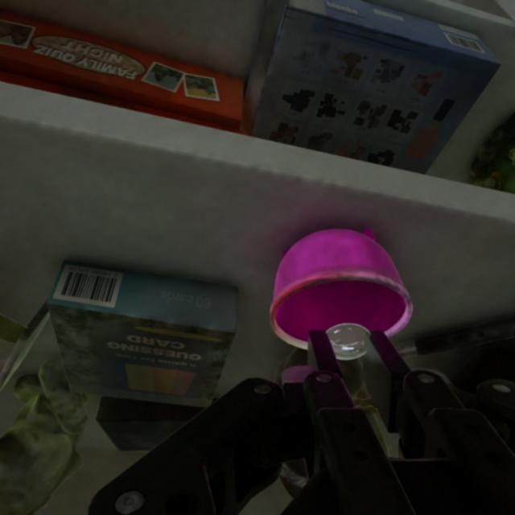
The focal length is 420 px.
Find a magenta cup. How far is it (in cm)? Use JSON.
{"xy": [319, 294], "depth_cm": 20.8}
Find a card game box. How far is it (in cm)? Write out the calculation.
Location: (125, 335)
Edges: (52, 323), (229, 350)
Size in the image = sqrt((229 - 52)**2 + (350 - 323)**2) = 179 px
Actual size ~ 8.5 cm
Distance from the camera = focal length * actual size / size in the image = 420 * 8.5 / 179 = 19.9 cm
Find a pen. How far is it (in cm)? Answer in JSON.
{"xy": [456, 338], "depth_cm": 24.4}
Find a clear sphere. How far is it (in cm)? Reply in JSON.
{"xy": [350, 335], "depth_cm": 15.8}
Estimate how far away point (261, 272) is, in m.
0.21
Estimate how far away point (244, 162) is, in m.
0.16
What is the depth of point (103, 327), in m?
0.20
